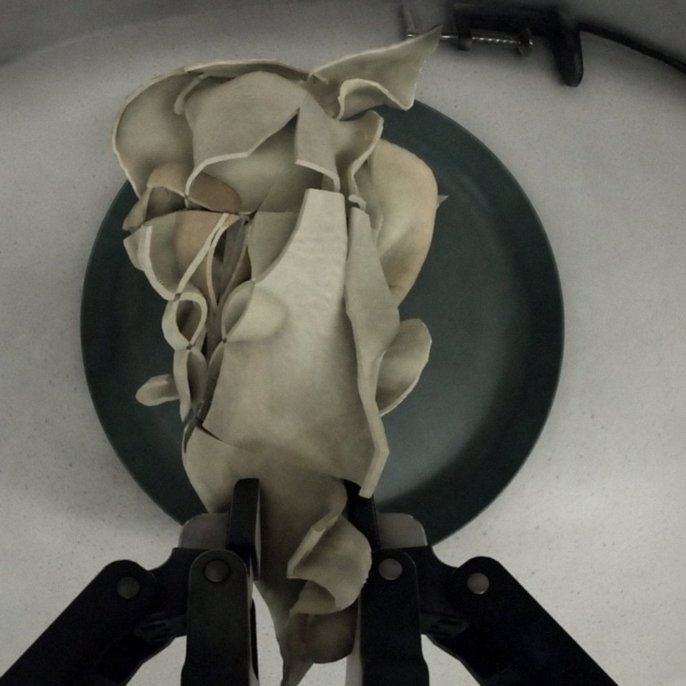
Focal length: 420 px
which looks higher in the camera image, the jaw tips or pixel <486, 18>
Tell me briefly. Pixel <486, 18> is higher in the camera image.
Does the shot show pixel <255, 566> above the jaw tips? No.
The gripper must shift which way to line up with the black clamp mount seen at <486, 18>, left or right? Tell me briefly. The black clamp mount seen at <486, 18>? right.
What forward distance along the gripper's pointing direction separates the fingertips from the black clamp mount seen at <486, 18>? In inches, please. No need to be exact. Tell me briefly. That'd be 8 in.
